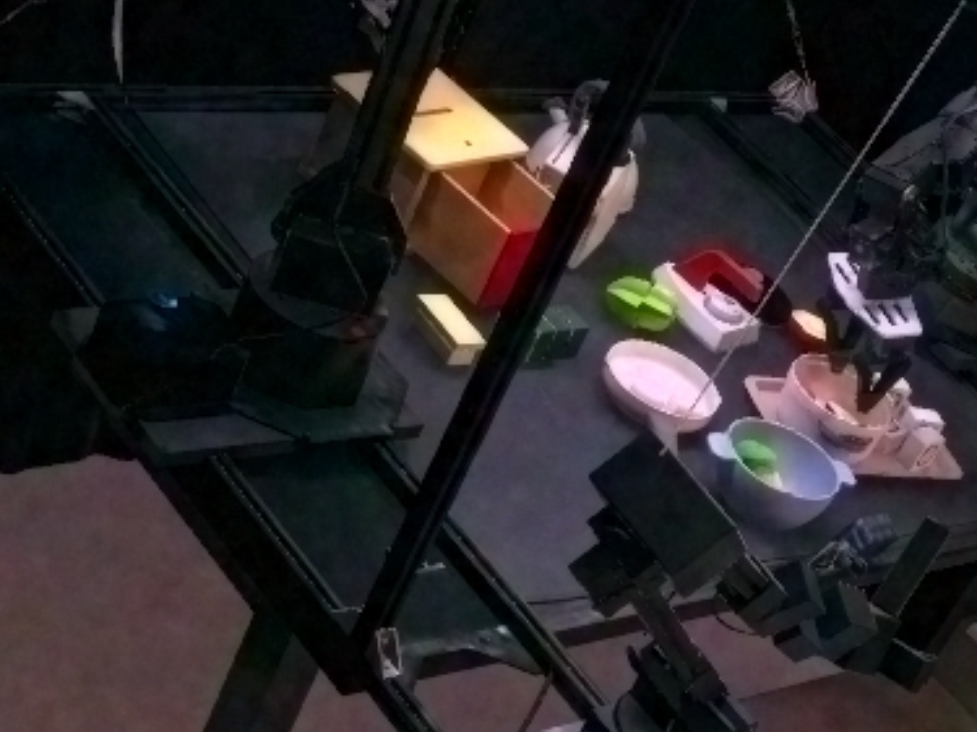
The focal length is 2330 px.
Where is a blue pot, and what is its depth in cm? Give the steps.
Position in the image: (772, 509)
Edges: (712, 432), (821, 510)
Span in pixels = √((821 - 712)² + (510 - 432)²) = 134 px
Actual span ≈ 12.5 cm
Distance = focal length × actual span / span in pixels = 2330 × 12.5 / 134 = 217.4 cm
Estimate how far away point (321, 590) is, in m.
1.82
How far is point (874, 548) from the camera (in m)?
2.19
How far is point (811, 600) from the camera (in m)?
1.65
